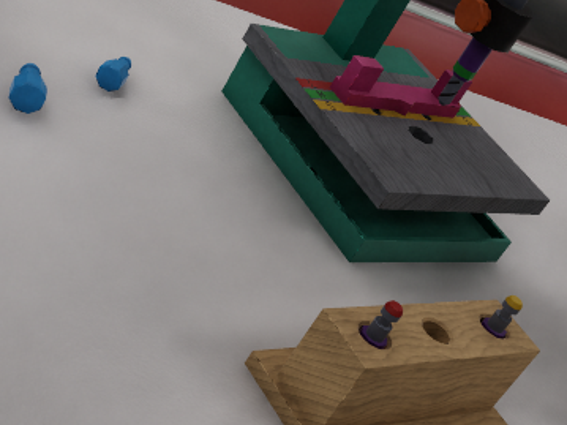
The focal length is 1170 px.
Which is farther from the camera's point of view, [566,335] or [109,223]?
[566,335]

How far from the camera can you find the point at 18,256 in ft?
1.958

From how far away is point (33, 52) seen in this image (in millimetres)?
767

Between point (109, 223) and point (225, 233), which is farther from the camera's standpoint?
point (225, 233)

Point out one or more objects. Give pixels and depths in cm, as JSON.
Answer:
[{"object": "large rivet", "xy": [32, 98], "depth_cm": 69.8}, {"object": "bit block", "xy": [439, 367], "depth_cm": 60.5}, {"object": "stop", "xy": [397, 97], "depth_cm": 81.4}, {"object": "green drilling stand", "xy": [285, 98], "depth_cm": 83.2}]

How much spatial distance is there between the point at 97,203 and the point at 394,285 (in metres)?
0.207

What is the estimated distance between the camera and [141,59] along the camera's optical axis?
0.834m

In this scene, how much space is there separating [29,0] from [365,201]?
0.909ft

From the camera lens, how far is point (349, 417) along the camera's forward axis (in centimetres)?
59.2

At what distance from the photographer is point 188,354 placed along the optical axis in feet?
1.981

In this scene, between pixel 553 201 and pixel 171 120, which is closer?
pixel 171 120

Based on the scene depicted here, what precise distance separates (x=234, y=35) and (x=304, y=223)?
9.44 inches

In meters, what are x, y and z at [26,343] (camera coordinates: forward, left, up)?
(0.550, 0.122, -0.062)

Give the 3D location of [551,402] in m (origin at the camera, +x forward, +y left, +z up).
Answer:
(0.742, -0.167, -0.118)

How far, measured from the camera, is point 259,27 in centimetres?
82.1

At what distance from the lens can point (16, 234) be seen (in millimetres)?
610

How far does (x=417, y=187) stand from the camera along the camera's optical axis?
0.743 metres

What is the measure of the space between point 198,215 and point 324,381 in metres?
0.168
